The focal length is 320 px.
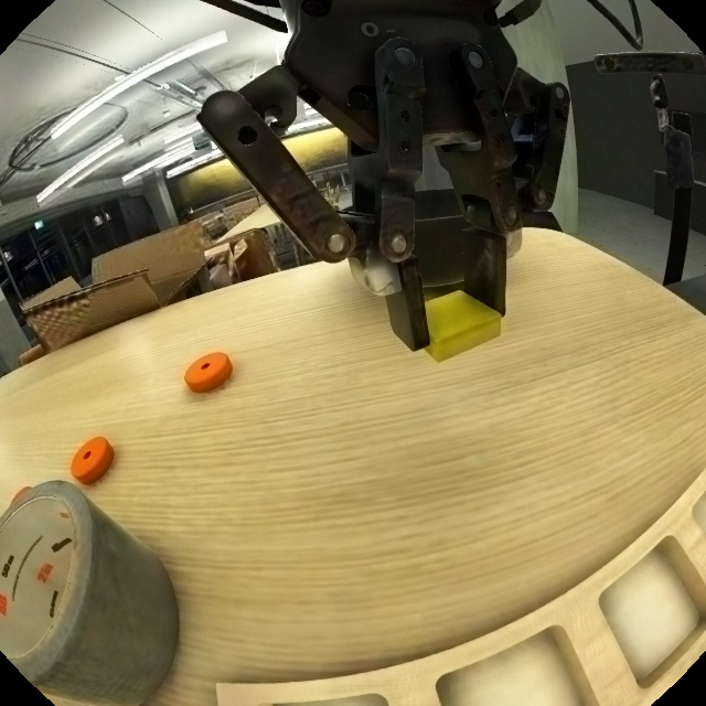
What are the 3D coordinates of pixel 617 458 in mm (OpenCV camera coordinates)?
(114, 45, 98)

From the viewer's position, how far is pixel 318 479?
131 mm

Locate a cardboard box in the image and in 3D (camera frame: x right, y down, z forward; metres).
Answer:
[117,300], at (-0.347, -0.077, 0.375)

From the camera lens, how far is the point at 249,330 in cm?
26.9

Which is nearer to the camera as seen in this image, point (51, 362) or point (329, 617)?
point (329, 617)

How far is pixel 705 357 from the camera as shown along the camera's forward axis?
116 millimetres

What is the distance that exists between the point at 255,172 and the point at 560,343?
18.6 cm

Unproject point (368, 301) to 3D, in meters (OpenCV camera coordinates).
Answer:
(0.013, -0.043, 0.264)

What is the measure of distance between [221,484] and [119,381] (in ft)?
0.66

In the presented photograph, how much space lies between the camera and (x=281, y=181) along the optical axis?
0.235 feet

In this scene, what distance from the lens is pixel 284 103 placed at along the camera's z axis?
0.07 meters

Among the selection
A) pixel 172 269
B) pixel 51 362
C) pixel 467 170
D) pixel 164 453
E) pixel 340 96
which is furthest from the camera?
pixel 172 269

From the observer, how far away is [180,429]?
0.18 metres

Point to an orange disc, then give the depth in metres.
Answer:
(94, 456), 0.151 metres

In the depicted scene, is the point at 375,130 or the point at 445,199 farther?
the point at 445,199

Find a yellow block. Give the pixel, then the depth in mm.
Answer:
[470, 324], 114 mm

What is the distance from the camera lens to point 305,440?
0.15m

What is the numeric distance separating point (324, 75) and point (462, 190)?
2.67 inches

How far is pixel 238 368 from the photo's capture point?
220 mm

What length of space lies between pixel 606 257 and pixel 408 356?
0.27 m
